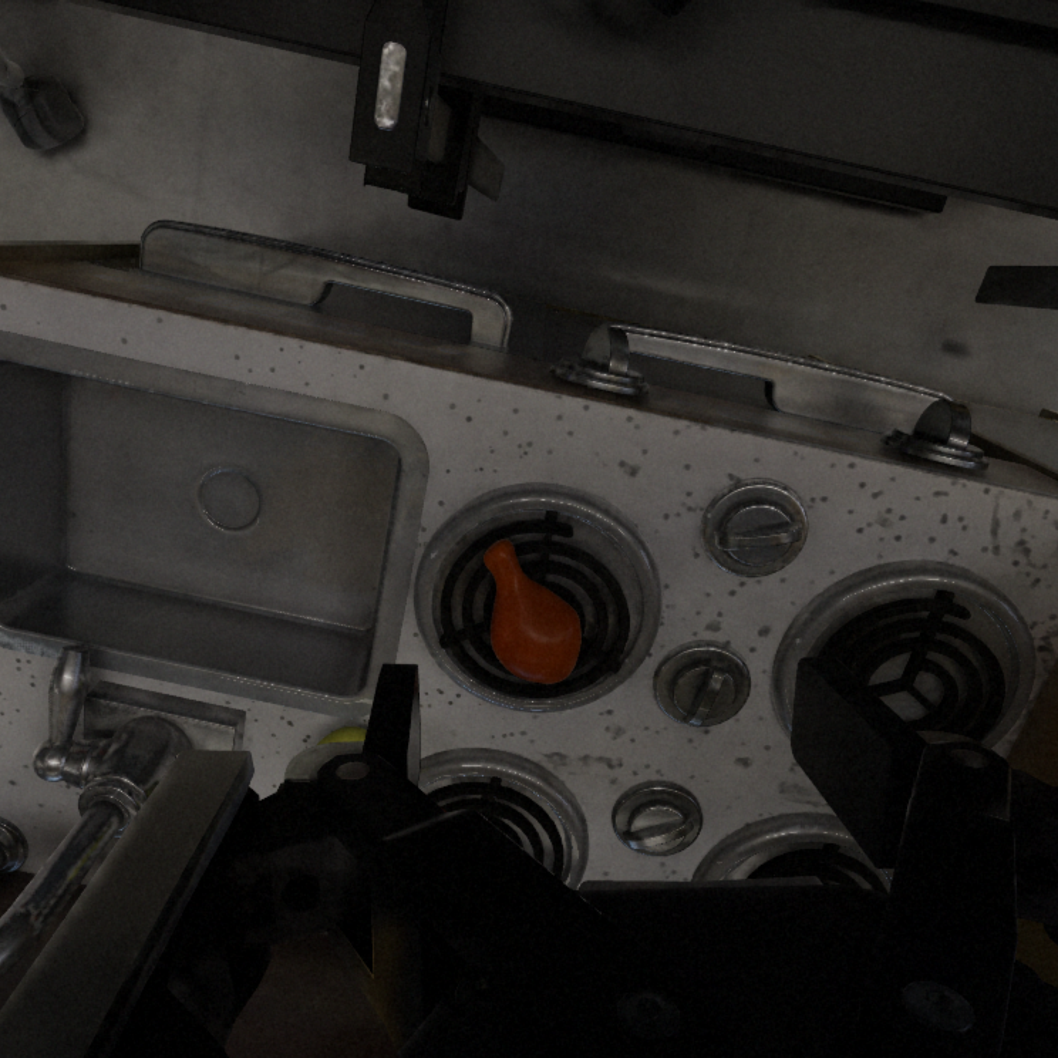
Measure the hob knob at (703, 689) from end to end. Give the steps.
Physical span ≈ 3.5 cm
Edges: (675, 704), (733, 675)
Span in pixels = √((733 − 675)² + (704 − 675)²) = 65 px
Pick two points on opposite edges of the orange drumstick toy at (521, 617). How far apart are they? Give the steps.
Physical span ≈ 4.1 cm
Edges: (492, 646), (550, 591)
Span in pixels = √((550 − 492)² + (646 − 591)²) = 80 px
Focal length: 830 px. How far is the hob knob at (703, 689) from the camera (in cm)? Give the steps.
Distance from the camera = focal length × physical span / span in pixels = 830 × 3.5 / 65 = 44.7 cm
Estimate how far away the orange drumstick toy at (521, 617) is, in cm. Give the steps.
Distance from the camera = focal length × physical span / span in pixels = 830 × 4.1 / 80 = 42.5 cm
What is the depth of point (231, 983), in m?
0.106
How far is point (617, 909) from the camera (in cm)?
9.1
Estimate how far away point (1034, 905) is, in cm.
11.7
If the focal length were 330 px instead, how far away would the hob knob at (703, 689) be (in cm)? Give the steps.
Distance from the camera = focal length × physical span / span in pixels = 330 × 3.5 / 65 = 17.8 cm
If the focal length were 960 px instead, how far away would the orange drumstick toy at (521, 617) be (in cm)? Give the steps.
Distance from the camera = focal length × physical span / span in pixels = 960 × 4.1 / 80 = 49.2 cm
